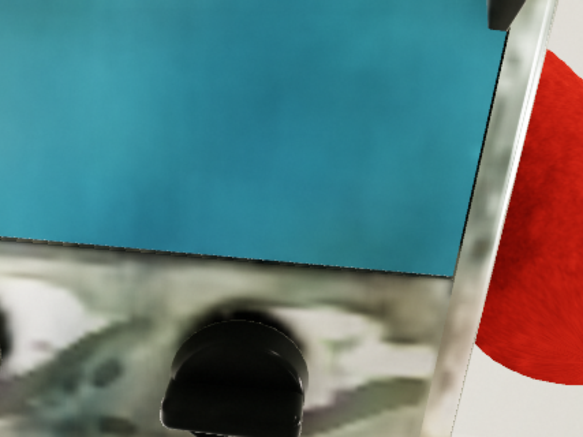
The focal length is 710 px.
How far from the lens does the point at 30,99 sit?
0.527 ft

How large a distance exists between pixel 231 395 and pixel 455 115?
87 mm

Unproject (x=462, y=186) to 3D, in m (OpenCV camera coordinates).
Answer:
(0.041, -0.008, 0.169)

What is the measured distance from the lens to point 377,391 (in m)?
0.196

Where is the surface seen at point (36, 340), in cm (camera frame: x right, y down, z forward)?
(-6.8, 3.2, 18.9)

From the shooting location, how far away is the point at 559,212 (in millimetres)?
213

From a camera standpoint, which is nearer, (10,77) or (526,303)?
(10,77)

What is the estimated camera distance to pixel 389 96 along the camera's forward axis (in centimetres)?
16.0

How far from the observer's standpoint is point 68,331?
0.188 meters

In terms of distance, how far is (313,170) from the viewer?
0.168 metres

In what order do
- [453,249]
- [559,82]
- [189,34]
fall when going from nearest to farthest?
[189,34] < [453,249] < [559,82]

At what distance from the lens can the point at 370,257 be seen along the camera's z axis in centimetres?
17.7

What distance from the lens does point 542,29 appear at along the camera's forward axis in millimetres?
156

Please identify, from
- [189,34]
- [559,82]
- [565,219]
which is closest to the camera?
[189,34]

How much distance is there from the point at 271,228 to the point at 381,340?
4.4 cm

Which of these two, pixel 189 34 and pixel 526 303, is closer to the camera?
pixel 189 34

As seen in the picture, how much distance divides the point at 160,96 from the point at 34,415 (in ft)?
0.331

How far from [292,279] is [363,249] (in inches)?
0.78

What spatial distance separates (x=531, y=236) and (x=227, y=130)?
0.339 ft

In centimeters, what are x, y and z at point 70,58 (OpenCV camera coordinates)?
(-4.9, -3.5, 15.7)

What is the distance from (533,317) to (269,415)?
89 millimetres

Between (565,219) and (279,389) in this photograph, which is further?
(565,219)

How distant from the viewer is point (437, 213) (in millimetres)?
172
